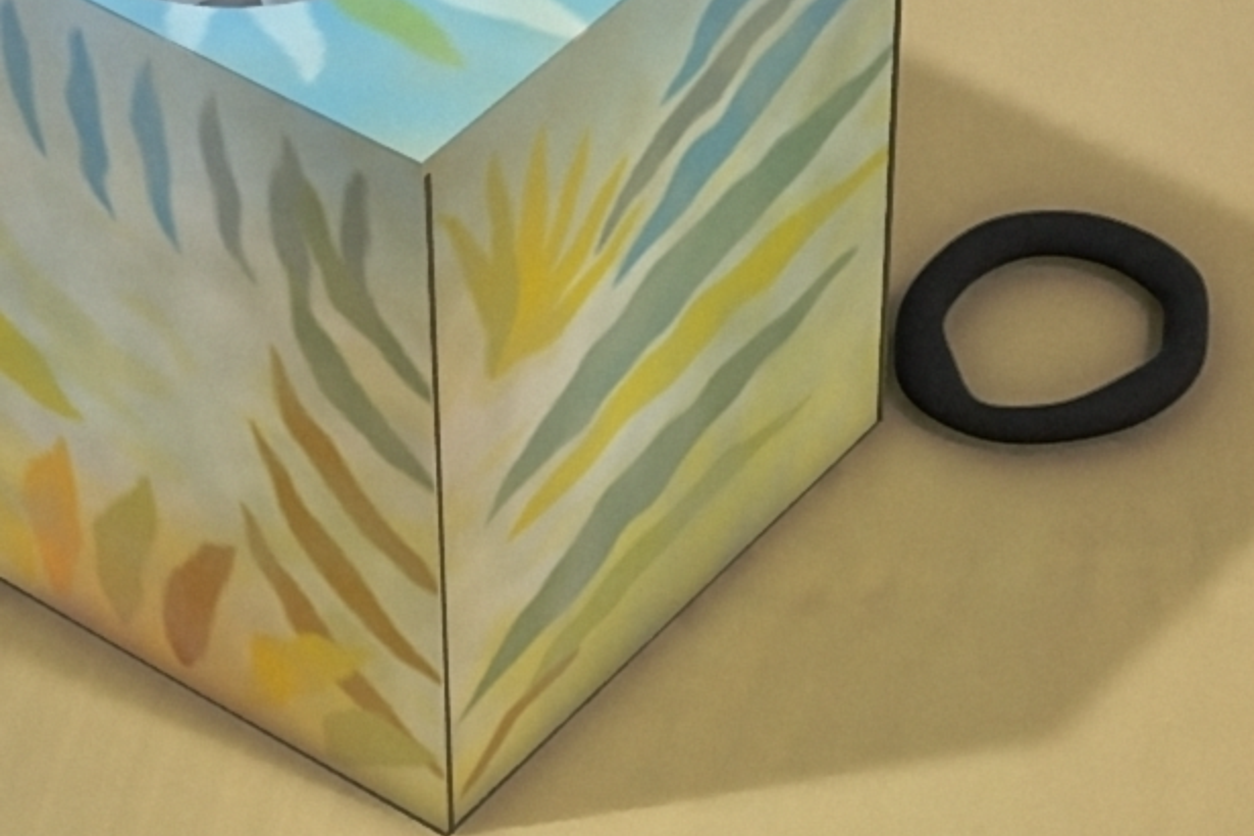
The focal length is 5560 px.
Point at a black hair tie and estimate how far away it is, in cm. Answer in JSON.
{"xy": [1008, 241], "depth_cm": 89.8}
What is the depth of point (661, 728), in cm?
82.7
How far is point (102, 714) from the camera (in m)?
0.829
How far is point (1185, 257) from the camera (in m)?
0.898
